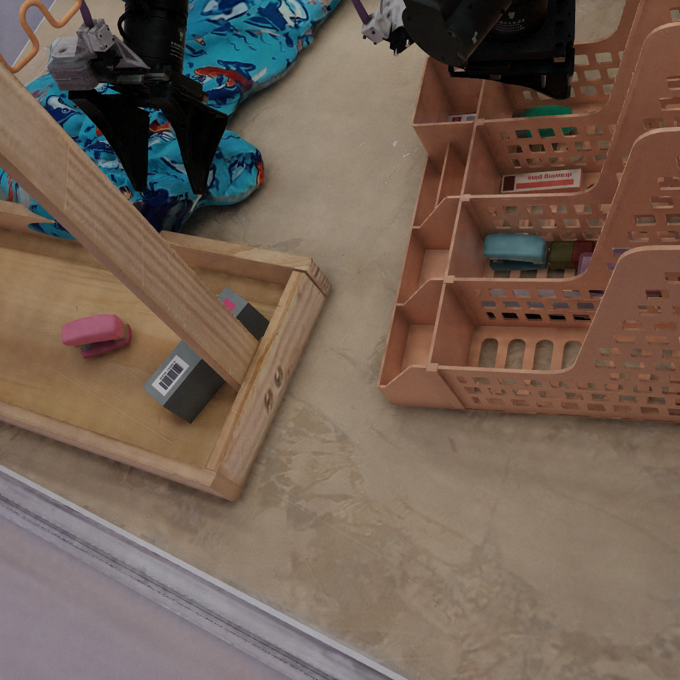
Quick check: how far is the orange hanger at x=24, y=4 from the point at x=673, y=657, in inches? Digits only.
25.7
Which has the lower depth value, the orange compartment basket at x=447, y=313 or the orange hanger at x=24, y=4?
orange hanger
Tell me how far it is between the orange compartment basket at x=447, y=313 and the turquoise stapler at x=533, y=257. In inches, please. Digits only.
4.2
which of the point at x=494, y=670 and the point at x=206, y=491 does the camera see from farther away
point at x=206, y=491
